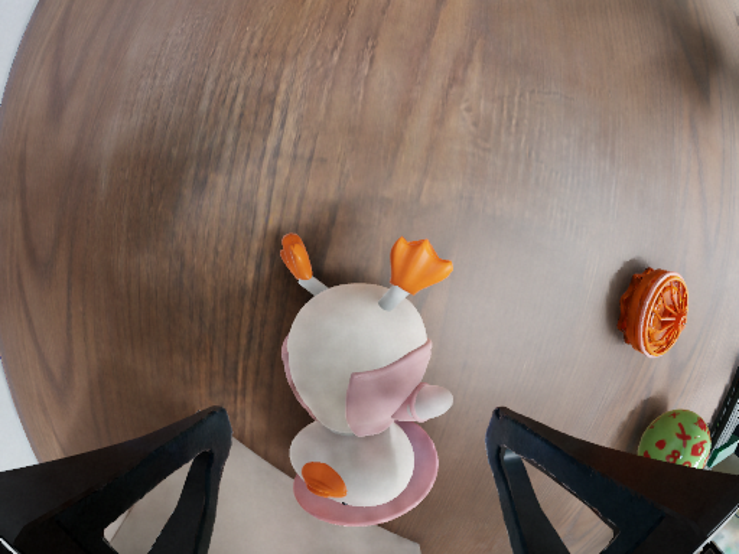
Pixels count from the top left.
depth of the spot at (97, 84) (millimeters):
109
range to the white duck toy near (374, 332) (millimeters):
93
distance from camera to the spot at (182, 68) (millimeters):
113
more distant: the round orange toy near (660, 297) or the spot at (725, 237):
spot at (725, 237)
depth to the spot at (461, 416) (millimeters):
152
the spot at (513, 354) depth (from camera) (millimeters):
147
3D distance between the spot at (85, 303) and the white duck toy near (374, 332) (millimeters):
170
